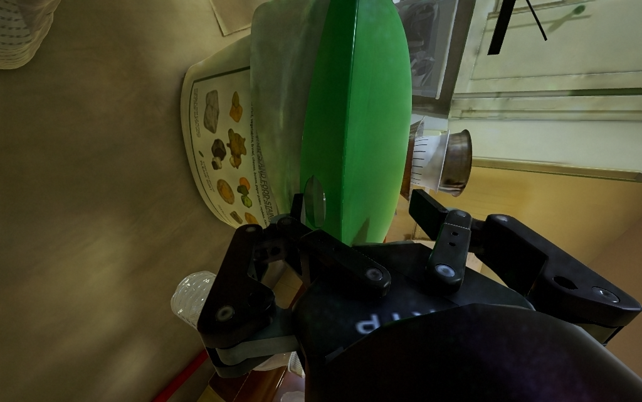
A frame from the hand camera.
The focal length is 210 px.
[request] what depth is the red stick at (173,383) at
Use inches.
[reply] 11.5 in.
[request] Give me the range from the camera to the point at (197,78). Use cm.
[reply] 21.5 cm.
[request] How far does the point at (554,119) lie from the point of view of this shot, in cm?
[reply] 105.7 cm.
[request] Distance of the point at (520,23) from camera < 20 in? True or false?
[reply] False.
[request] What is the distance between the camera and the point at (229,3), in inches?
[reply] 10.6 in.
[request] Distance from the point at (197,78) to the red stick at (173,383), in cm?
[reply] 40.3 cm.
